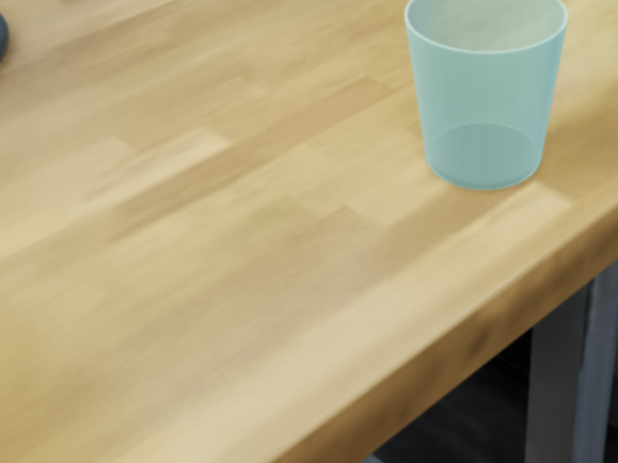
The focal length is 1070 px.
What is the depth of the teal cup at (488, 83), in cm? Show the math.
Physical size ≈ 6.6 cm
Edges: (414, 83), (555, 83)
Size in the image = 555 − 414 = 141 px
Depth = focal length × physical size / size in the image = 1070 × 6.6 / 141 = 50.1 cm
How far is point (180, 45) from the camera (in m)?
0.65
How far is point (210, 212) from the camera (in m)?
0.51
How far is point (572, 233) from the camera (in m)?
0.50
